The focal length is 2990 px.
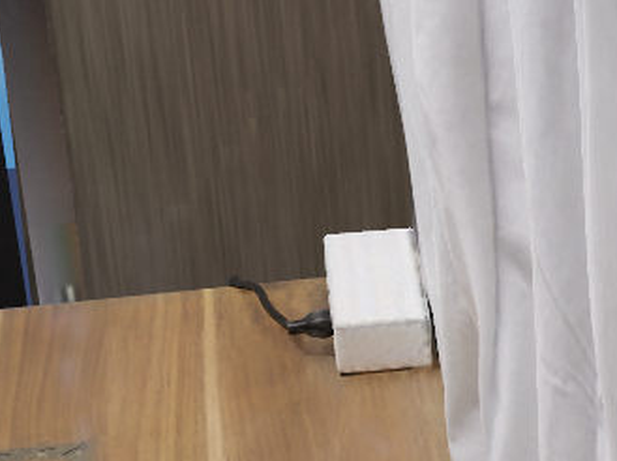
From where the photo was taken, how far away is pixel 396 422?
2.20m

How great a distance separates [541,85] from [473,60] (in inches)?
12.00

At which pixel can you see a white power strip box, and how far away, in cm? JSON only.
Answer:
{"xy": [374, 334], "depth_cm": 224.2}

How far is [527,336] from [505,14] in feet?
0.60

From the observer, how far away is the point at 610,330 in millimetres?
1106

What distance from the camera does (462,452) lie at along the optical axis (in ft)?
6.54

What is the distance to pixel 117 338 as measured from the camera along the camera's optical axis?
2338 millimetres

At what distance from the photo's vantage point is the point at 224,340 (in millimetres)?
2322

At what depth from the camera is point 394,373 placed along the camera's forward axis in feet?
7.41

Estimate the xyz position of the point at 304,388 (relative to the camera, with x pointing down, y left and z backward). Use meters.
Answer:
(0.119, 0.003, -2.252)

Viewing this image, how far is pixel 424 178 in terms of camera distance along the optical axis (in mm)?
2155

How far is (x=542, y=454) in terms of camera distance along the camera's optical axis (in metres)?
1.37

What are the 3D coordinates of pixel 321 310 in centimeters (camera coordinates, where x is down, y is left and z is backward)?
(6.1, -1.0, -228.3)

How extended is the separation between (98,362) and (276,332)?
14.1 cm
